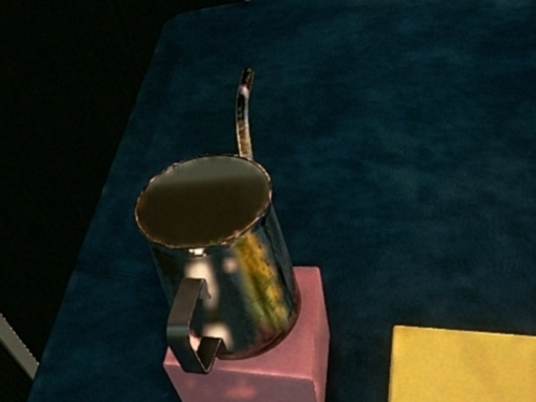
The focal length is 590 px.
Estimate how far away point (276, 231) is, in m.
0.271
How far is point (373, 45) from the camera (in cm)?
59.2
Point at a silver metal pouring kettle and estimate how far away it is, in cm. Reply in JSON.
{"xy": [220, 240], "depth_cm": 24.6}
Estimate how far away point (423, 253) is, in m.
0.401
